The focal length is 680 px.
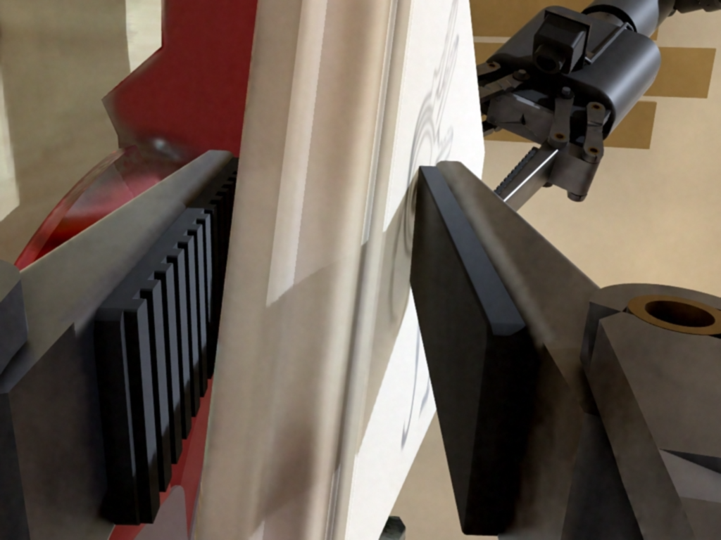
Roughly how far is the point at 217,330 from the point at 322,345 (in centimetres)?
1.3

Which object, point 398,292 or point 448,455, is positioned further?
point 398,292

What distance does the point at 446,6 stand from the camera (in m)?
0.119

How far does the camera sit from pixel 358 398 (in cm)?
8.6

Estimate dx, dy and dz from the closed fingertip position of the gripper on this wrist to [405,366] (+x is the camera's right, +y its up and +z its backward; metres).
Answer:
(0.013, -0.026, -0.014)

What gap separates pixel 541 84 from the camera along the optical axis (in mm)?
407

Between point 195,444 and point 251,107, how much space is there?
14.9 cm

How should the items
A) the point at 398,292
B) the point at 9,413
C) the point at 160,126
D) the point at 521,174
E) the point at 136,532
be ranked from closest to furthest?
the point at 9,413
the point at 398,292
the point at 136,532
the point at 160,126
the point at 521,174

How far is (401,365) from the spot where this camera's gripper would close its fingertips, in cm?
2.9

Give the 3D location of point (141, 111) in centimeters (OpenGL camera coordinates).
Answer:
(-8.2, 6.0, -25.4)

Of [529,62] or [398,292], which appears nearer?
[398,292]

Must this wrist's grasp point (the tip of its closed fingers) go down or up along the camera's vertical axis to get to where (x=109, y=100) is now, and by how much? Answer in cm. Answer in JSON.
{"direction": "up", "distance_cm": 5.6}

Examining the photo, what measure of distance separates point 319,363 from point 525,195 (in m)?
0.290

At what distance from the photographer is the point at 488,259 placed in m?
0.067

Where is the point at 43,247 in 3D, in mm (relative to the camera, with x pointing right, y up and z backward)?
(-100, 7, -214)

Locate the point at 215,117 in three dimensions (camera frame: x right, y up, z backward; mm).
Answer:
(-53, 56, -250)

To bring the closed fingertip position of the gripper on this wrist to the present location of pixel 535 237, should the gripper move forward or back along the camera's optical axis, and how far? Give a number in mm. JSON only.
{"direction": "back", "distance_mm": 41}

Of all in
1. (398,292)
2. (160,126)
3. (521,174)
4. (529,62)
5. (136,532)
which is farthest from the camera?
(529,62)

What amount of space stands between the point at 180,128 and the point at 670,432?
24.6 centimetres

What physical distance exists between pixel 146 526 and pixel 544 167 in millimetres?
265

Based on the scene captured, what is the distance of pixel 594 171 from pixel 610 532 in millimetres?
345

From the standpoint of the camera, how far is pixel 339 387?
85 millimetres

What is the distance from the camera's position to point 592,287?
0.191ft

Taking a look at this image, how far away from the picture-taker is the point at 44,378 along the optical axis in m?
0.043

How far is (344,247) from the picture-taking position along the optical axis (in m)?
0.084

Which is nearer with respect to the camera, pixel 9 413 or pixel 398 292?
pixel 9 413

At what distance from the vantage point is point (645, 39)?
1.422 ft
